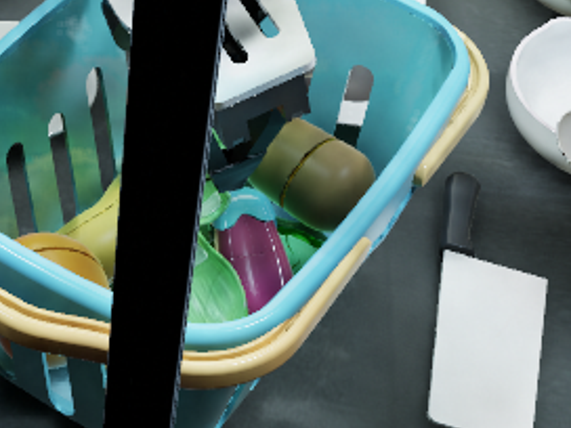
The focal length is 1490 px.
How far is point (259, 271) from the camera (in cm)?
68.5
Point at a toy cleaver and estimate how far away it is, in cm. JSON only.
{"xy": [483, 347], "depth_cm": 70.0}
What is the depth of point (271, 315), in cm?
54.7
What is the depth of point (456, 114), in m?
0.65
